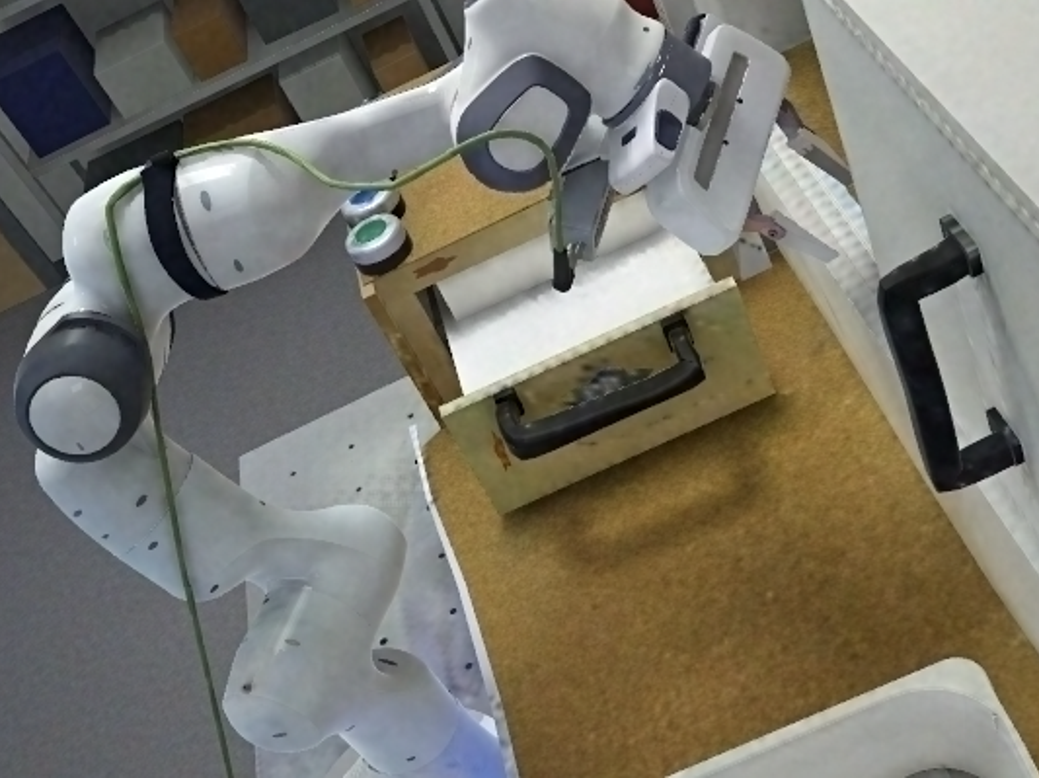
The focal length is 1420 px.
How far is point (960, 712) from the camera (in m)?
1.124
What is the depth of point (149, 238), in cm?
107.7
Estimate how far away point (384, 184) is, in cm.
103.0
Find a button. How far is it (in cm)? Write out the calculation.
Location: (363, 256)
Opposite edges: (350, 258), (407, 230)
Size in the image = sqrt((407 - 350)^2 + (258 - 230)^2) = 64 px
True size ≈ 7.0 cm
Depth = focal length * true size / size in the image = 1420 * 7.0 / 64 = 155.3 cm
